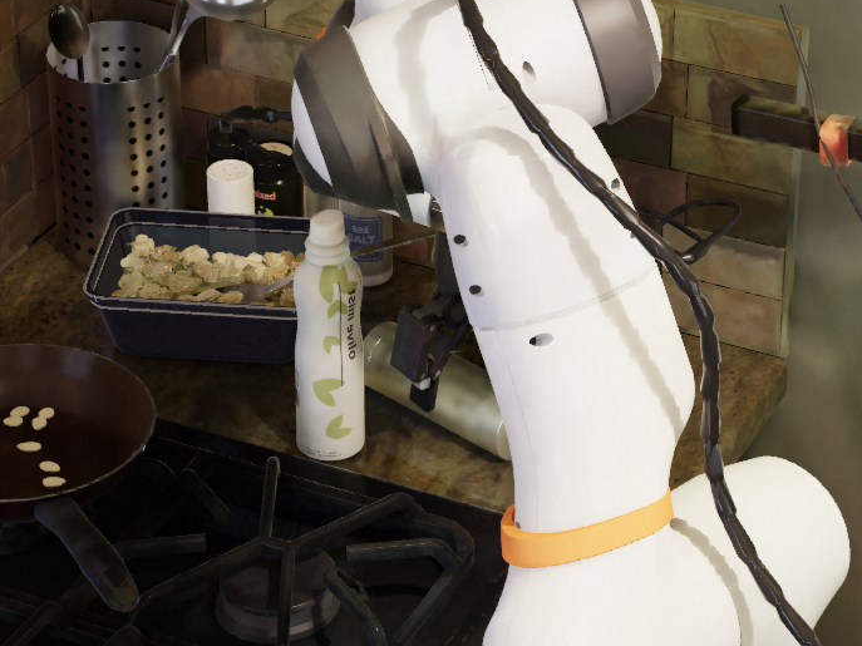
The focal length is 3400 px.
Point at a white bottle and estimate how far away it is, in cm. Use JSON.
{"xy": [331, 415], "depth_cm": 255.8}
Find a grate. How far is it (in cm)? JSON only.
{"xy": [422, 522], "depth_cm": 246.3}
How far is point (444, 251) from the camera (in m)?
2.493
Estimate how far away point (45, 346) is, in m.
2.522
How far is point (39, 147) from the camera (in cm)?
282.0
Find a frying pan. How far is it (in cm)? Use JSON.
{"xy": [114, 430], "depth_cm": 249.0}
